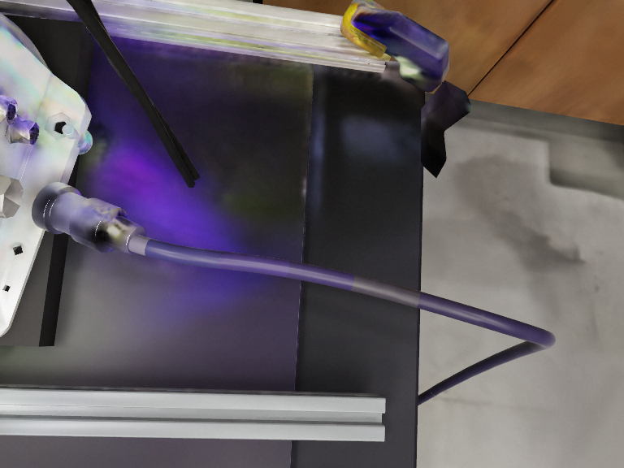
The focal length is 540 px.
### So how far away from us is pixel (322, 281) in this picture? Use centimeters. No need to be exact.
Around 30 centimeters.

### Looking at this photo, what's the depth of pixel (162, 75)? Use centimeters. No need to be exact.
Around 37 centimeters.

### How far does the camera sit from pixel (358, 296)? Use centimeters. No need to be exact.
Around 37 centimeters.

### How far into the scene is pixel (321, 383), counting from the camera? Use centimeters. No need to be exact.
Around 36 centimeters.

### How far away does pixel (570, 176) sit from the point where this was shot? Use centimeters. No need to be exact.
Around 134 centimeters.

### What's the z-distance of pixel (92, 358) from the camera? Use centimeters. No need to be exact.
Around 33 centimeters.

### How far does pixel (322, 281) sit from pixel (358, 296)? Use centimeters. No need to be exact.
Around 8 centimeters.

